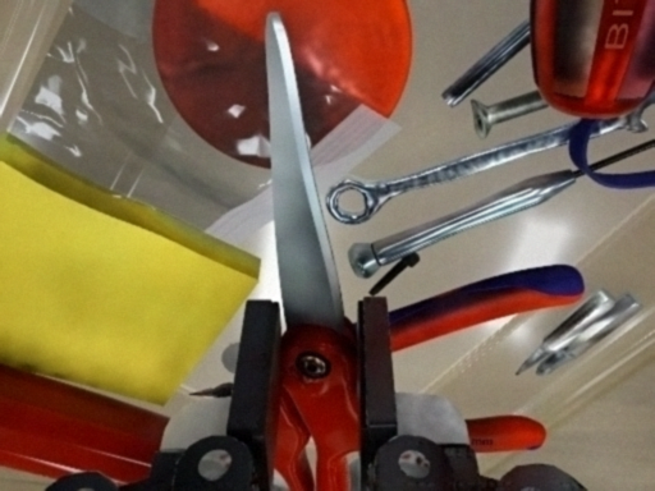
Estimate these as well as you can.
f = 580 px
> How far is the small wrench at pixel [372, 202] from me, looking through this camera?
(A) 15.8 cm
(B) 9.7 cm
(A)
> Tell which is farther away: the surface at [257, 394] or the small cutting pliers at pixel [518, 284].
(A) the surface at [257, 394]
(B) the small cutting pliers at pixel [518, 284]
(B)
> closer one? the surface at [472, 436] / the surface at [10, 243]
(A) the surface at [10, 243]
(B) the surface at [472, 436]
(A)
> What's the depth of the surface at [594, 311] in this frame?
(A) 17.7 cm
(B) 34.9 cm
(A)
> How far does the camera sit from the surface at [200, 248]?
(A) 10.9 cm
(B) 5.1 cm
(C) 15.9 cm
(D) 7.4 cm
(C)
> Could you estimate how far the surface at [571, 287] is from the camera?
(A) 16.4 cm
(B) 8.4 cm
(A)
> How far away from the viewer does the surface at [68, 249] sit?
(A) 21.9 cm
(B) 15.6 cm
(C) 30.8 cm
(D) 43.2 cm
(B)
